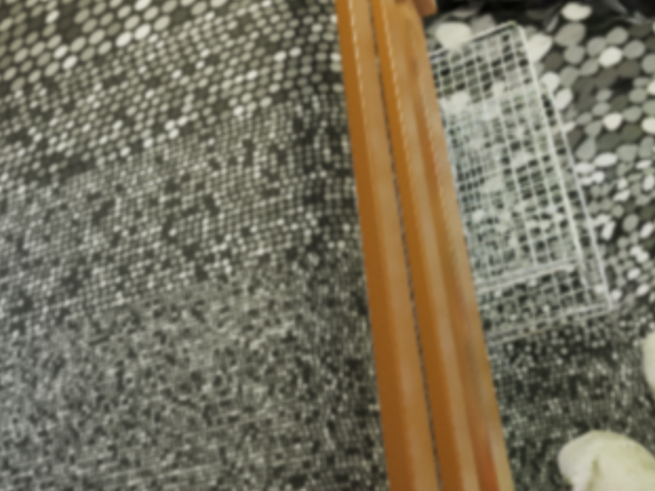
Q: What depth would a depth sensor at the camera report for the point at x=481, y=365? A rough figure will do.
A: 1.00 m
Q: Would the point at x=13, y=66 be more than 3 m from the camera in this shot?
A: no
Q: How far into the scene is the point at x=234, y=85, counting from the camera? A rough figure will do.
A: 1.11 m
Q: Can you estimate how far the point at x=89, y=222 is from the point at x=150, y=116? A rough figure will do.
A: 0.17 m
